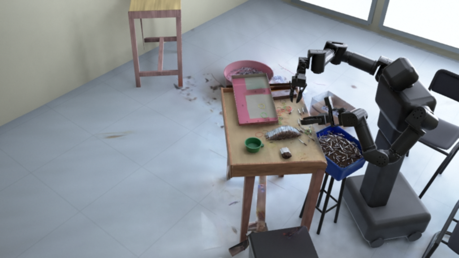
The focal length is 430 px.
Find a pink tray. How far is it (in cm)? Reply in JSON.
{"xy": [251, 88], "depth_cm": 285.9}
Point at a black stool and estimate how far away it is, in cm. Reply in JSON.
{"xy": [318, 204], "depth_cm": 317.9}
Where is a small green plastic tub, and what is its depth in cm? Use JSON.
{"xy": [255, 146], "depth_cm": 248.8}
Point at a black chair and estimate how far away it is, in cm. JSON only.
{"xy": [454, 241], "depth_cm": 247.8}
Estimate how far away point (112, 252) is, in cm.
282.1
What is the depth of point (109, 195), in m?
3.193
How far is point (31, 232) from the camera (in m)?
2.909
